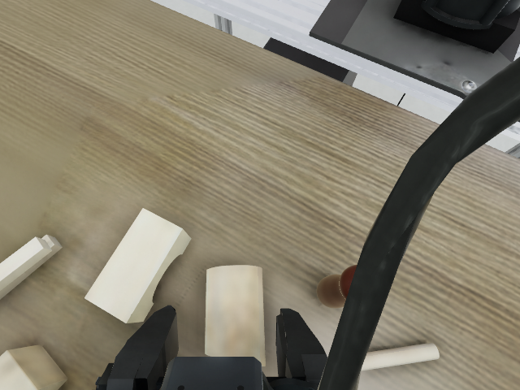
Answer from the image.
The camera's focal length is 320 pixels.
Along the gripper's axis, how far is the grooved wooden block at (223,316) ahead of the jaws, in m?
About 0.008 meters
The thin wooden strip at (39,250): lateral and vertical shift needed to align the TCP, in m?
0.119 meters left, 0.024 meters up
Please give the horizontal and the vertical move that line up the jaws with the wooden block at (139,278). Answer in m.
0.051 meters left, 0.015 meters up
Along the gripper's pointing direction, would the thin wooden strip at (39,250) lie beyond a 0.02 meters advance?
Yep
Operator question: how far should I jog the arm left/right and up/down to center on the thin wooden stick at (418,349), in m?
0.110 meters right, 0.026 meters down
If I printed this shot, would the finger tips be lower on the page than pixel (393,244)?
Yep
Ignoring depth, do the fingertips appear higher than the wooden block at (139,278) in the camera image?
Nope
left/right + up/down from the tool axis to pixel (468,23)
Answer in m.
0.181 meters right, 0.173 meters up
